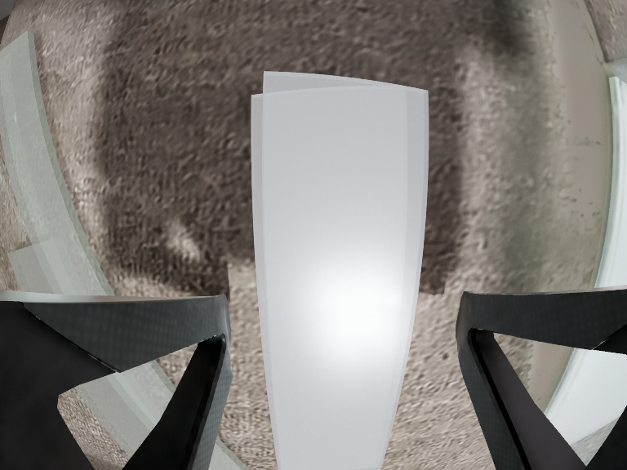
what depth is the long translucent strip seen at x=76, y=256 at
Around 0.076 m.
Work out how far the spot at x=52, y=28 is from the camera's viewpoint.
Around 0.067 m.
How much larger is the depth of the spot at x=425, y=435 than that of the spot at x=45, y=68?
Around 0.034 m.
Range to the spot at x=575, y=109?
Around 0.079 m.
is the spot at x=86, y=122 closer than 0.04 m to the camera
Nope.
